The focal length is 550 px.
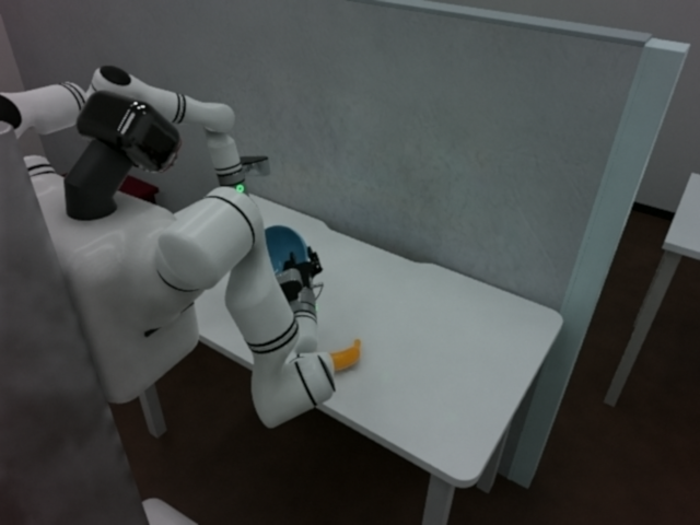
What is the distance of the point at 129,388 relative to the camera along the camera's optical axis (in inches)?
31.17

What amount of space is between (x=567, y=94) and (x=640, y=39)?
16.8 cm

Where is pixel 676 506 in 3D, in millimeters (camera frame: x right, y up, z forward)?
(1069, -800, 1816)

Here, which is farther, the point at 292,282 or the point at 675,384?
the point at 675,384

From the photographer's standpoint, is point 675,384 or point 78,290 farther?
point 675,384

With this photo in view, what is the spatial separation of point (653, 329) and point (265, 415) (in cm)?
233.4

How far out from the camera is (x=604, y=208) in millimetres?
1262

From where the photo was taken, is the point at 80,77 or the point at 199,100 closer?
the point at 199,100

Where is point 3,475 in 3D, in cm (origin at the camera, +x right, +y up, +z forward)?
(-42.3, -26.0, 67.7)

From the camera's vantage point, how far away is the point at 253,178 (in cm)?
190.2

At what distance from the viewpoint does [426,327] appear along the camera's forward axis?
138.3cm

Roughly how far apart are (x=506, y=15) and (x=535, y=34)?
92mm

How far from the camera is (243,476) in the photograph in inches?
73.64

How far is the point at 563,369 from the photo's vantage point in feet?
5.048

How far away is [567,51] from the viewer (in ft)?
3.782

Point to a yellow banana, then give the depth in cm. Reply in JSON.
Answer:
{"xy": [341, 359], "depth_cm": 123.7}

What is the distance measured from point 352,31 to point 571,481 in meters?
1.598

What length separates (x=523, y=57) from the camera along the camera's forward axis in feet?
3.962
